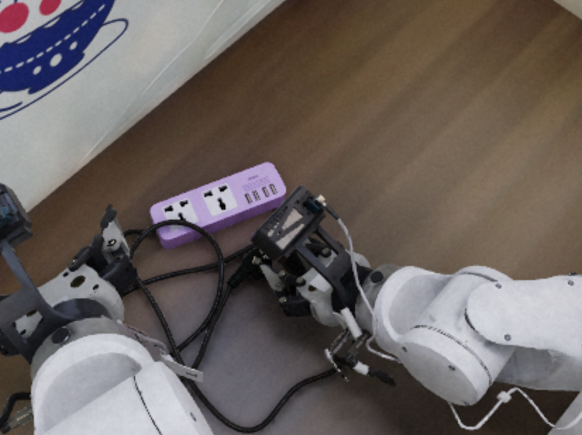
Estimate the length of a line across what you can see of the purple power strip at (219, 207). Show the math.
True size ≈ 5.5 cm
Endpoints: (210, 183), (226, 226)
Size in pixels = √((226 − 210)² + (226 − 183)²) = 46 px
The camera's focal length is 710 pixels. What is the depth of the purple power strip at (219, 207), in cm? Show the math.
Depth = focal length × true size ÷ size in pixels = 710 × 5.5 ÷ 46 = 84.9 cm
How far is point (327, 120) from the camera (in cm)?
92.0
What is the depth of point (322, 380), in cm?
78.9
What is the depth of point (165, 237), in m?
0.817
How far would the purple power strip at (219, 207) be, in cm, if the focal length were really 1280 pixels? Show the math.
Depth = focal length × true size ÷ size in pixels = 1280 × 5.5 ÷ 46 = 153.0 cm
